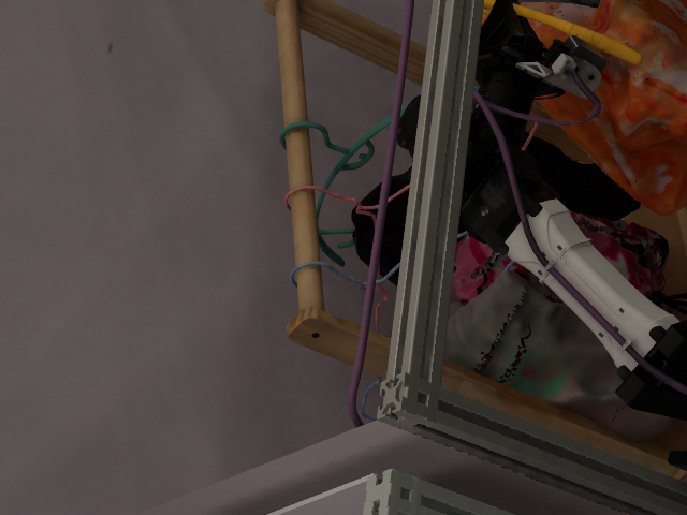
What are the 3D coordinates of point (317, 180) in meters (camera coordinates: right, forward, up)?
(-0.034, 3.225, 0.099)

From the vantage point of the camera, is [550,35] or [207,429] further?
[207,429]

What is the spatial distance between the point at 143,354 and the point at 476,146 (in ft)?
2.31

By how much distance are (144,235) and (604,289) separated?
2.750 feet

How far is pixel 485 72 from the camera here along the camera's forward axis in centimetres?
250.7

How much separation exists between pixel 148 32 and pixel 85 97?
0.458 feet

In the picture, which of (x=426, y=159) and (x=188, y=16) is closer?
(x=426, y=159)

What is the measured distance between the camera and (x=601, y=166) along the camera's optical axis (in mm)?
2765

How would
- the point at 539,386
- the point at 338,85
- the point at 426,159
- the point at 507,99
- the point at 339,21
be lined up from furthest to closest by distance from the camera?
the point at 338,85 → the point at 339,21 → the point at 539,386 → the point at 507,99 → the point at 426,159

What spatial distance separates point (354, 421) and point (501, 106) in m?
0.70

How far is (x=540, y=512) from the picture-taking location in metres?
1.95

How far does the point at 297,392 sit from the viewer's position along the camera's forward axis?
10.203ft

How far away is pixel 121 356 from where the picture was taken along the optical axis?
297.4cm

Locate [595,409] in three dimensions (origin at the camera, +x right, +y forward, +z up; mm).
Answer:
(288, 2866, -174)

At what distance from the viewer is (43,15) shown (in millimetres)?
3050

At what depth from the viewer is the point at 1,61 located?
9.828 feet

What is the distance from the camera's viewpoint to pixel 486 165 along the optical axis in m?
2.45
